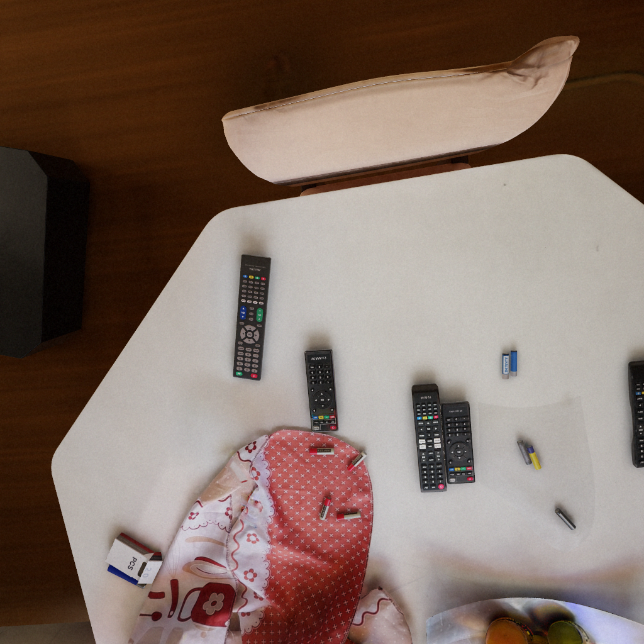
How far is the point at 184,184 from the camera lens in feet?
5.21

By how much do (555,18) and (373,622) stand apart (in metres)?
1.58

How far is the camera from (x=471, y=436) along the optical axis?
82.4 cm

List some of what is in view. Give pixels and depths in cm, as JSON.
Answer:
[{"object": "short black remote", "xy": [459, 421], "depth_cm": 82.1}, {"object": "clear plastic bag", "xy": [550, 475], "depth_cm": 83.1}, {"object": "long black remote", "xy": [256, 285], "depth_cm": 81.1}, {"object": "small carton", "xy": [143, 564], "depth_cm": 93.3}, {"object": "pink covered chair", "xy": [495, 114], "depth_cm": 58.0}]

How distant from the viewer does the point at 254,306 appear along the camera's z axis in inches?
32.29

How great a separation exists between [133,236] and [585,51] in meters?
1.47

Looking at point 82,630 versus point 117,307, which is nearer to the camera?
point 117,307

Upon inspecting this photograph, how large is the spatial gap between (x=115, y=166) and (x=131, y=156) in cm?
6.5

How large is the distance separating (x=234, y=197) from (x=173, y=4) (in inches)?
23.09

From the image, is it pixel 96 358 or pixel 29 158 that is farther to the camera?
pixel 96 358

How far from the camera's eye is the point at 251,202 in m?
1.57

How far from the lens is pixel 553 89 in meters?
0.55

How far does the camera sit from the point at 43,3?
152.6 cm

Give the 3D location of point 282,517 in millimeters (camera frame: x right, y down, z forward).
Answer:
(-71, 356, 900)

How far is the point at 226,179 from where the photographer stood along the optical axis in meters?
1.57

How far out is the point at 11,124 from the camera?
5.275ft

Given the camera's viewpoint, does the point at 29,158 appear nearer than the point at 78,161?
Yes

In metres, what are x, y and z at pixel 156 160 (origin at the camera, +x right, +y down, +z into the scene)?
(-0.529, -0.517, 1.581)
